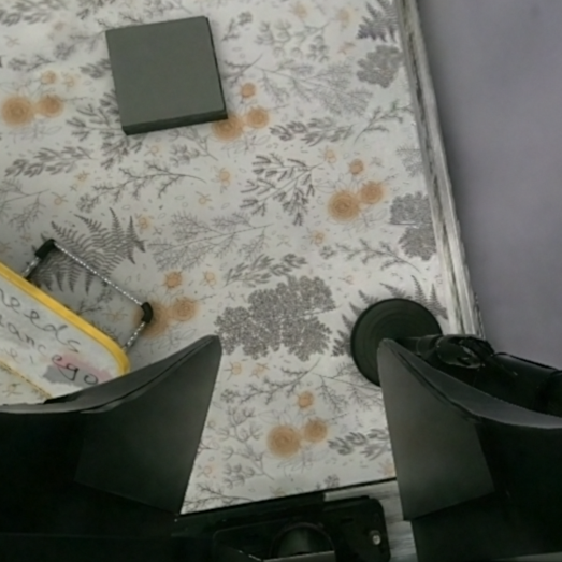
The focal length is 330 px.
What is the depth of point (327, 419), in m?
0.406
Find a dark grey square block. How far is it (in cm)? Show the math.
Location: (160, 77)
Opposite edges: (157, 22), (175, 127)
Size in the image = sqrt((175 - 157)^2 + (127 - 22)^2) = 107 px
Actual size ≈ 13.2 cm
Distance = focal length * actual size / size in the image = 330 * 13.2 / 107 = 40.7 cm
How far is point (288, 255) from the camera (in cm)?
41.7
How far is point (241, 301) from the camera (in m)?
0.411
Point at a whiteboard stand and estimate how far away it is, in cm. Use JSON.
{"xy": [42, 254], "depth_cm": 39.6}
